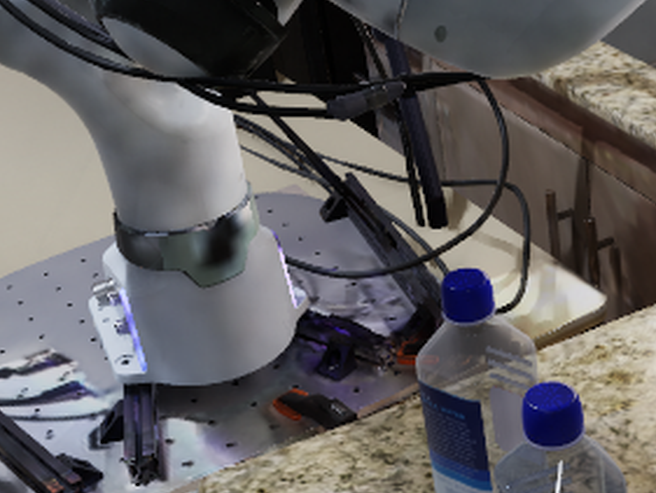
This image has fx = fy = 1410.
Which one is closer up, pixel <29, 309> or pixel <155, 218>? The closer one is pixel <155, 218>.
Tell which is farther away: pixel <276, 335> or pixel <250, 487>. The farther one is pixel <276, 335>.
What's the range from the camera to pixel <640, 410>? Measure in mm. Around 975 mm.
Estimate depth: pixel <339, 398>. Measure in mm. I'd say 1199 mm.
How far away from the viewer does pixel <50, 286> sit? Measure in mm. That's 1459 mm.
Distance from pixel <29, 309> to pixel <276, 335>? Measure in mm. Roughly 331 mm.
